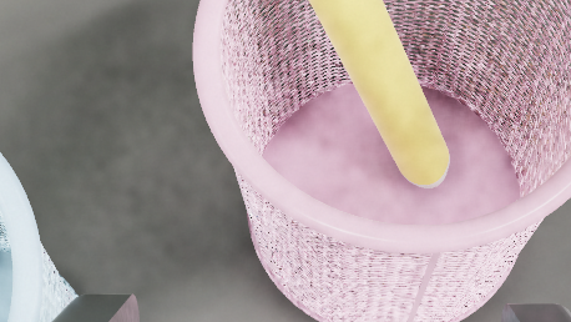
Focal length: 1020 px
Prompt: The pink cup @ (333, 181) and the yellow marker @ (360, 26): which one is nearer to the camera?
Response: The yellow marker

Prompt: The spot at pixel (460, 156) and the spot at pixel (484, 235): which one is nearer to the camera?
Response: The spot at pixel (484, 235)

Prompt: The spot at pixel (369, 18) and the spot at pixel (115, 220): which one is nearer to the camera?
Response: The spot at pixel (369, 18)

Prompt: What's the camera's distance to the spot at pixel (95, 141)?
Response: Roughly 313 mm

Prompt: Find the distance between the spot at pixel (121, 26) and the camera.
Response: Roughly 328 mm

